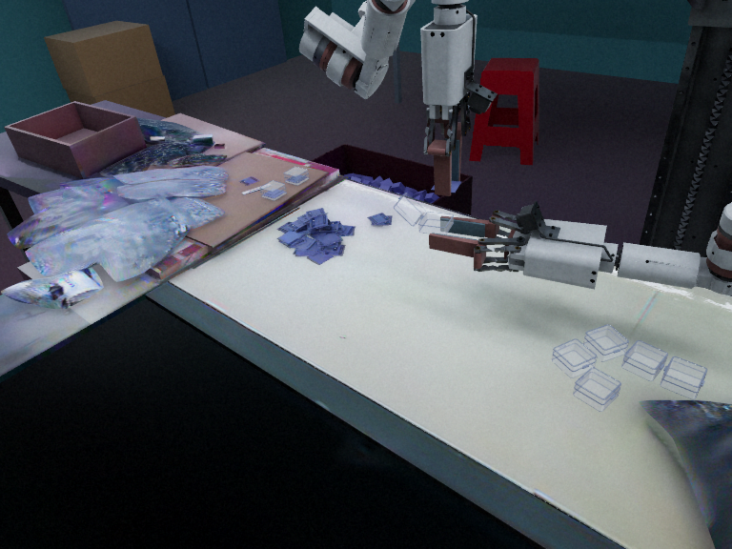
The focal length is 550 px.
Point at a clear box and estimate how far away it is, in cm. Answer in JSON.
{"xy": [605, 340], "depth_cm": 66.6}
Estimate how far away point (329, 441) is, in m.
0.611
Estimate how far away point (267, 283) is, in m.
0.856
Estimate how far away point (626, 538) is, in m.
0.491
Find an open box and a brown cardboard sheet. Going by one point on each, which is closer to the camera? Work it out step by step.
Open box: at (77, 147), depth ≈ 117.4 cm
Brown cardboard sheet: at (239, 216), depth ≈ 99.9 cm
Comparison: 99.9 < 117.4
Answer: brown cardboard sheet
